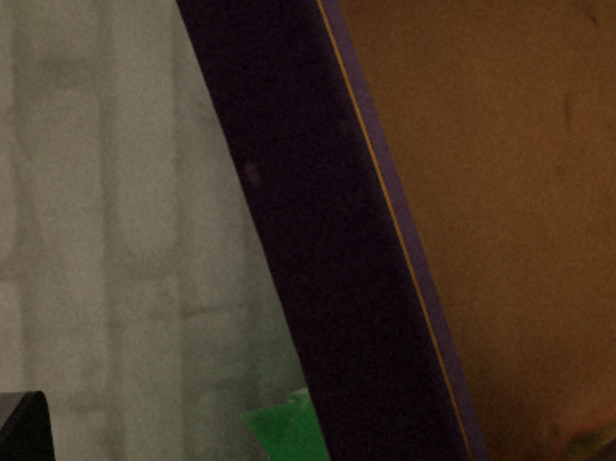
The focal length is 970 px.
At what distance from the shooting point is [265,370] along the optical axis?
26.60 inches

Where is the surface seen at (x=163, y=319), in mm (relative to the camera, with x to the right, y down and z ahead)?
(-90, 56, 605)

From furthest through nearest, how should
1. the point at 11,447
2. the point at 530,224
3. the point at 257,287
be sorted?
the point at 257,287
the point at 530,224
the point at 11,447

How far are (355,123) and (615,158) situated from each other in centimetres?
16.3

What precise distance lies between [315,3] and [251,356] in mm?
485

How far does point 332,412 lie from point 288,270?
3.6cm

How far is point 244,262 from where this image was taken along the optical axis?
0.658 metres

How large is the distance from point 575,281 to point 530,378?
0.040 meters

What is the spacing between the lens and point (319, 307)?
0.228 metres

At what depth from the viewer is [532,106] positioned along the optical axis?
0.313m

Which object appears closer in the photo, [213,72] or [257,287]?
[213,72]

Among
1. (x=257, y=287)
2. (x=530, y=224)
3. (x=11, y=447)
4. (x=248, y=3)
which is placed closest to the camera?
(x=11, y=447)

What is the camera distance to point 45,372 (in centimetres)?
54.0

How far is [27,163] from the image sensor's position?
0.529 meters

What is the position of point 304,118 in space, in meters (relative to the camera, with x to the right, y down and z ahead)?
(-0.001, -0.025, 0.214)

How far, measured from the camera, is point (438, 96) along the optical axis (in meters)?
0.288

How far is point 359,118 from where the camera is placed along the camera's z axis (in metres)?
0.200

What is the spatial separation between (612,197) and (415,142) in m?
0.088

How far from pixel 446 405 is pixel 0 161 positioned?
37.6 centimetres

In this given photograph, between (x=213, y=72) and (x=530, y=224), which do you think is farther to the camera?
(x=530, y=224)

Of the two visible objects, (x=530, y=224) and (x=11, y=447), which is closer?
(x=11, y=447)

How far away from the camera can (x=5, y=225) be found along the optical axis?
0.519m

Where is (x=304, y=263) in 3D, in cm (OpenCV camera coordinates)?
(-0.1, 0.8, 22.8)
